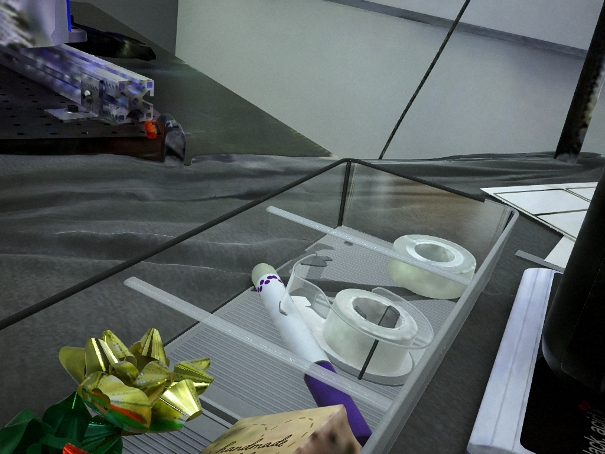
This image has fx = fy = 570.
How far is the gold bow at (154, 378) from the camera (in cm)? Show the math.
True size ≈ 4.3 cm
Endpoints: (78, 386), (208, 374)
Size in the image = √((208 - 78)² + (386 - 374)²) = 131 px
Distance from the camera = focal length · true size / size in the image = 570 · 4.3 / 131 = 18.7 cm
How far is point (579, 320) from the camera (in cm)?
21.8
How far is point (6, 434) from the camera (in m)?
0.186
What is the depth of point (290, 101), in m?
1.497
